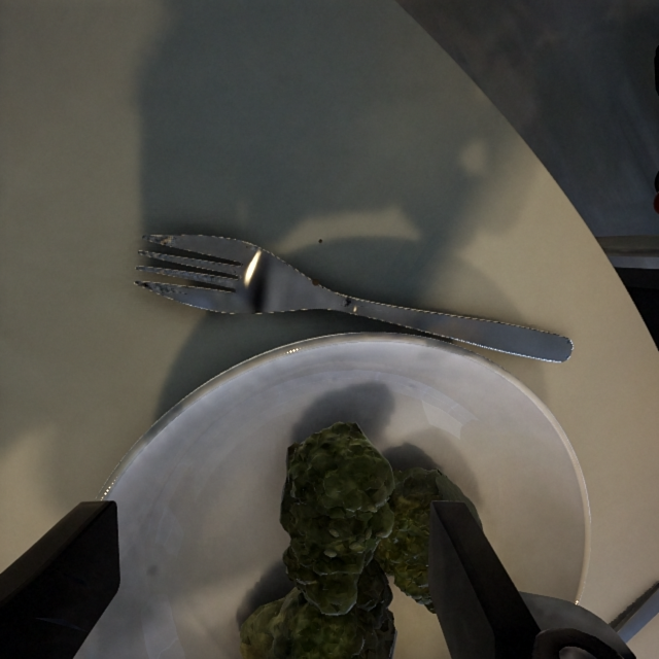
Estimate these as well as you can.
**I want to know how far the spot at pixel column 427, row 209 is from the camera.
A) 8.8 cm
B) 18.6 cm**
B) 18.6 cm

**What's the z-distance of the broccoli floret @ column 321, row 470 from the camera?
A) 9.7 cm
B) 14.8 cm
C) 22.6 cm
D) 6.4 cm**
B) 14.8 cm

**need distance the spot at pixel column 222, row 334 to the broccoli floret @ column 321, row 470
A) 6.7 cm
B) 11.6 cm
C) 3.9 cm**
A) 6.7 cm

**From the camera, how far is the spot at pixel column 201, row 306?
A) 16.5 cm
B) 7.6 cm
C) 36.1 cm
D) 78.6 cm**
A) 16.5 cm

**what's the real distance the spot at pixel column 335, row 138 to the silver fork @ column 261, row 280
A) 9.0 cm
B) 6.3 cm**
B) 6.3 cm

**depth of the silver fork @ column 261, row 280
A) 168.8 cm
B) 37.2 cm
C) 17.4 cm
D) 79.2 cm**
C) 17.4 cm

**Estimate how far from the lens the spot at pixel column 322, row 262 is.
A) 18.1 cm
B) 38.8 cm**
A) 18.1 cm

